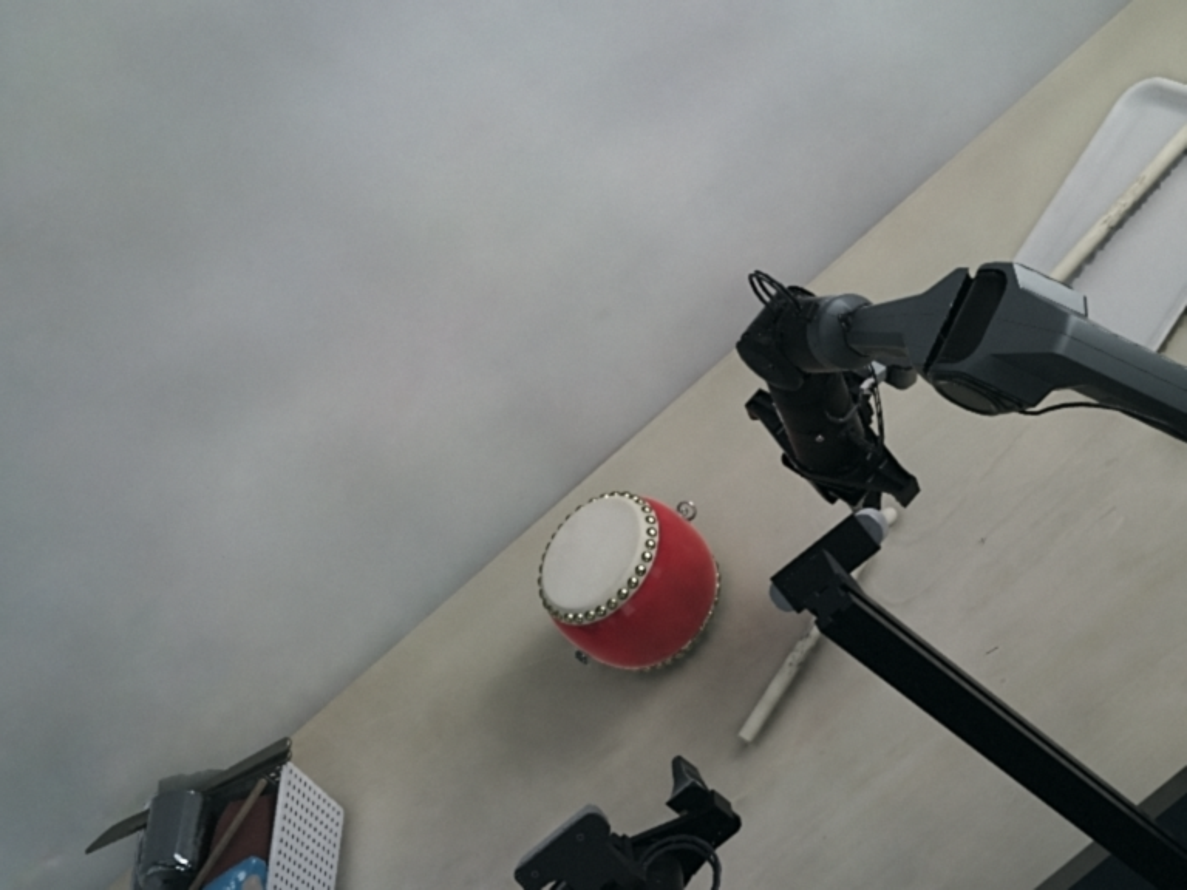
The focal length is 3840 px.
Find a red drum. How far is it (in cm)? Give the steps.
Pixel: (626, 580)
Edge pixels: (539, 570), (719, 592)
Size in pixels = √((719 - 539)² + (592 - 570)²) = 181 px
Physical size ≈ 15.2 cm
Distance from the camera = focal length · physical size / size in pixels = 3840 · 15.2 / 181 = 322.5 cm
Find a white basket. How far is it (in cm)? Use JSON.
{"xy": [319, 794], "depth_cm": 338.2}
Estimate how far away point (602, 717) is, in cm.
324.5
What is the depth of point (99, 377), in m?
3.188
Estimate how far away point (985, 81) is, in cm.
327.6
